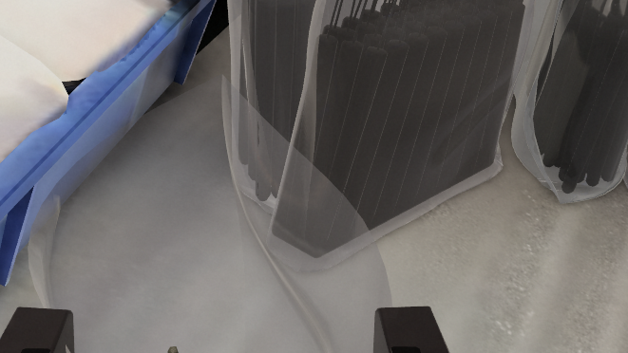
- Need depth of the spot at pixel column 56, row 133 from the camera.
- 0.42 m or so.
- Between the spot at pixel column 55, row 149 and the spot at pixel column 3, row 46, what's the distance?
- Around 0.05 m, point to point.
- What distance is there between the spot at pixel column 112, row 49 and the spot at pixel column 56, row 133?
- Around 0.06 m.
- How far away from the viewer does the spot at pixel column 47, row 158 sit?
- I'd say 0.41 m.
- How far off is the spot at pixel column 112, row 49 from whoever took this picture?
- The depth is 0.46 m.
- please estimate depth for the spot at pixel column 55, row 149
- 0.41 m, roughly.
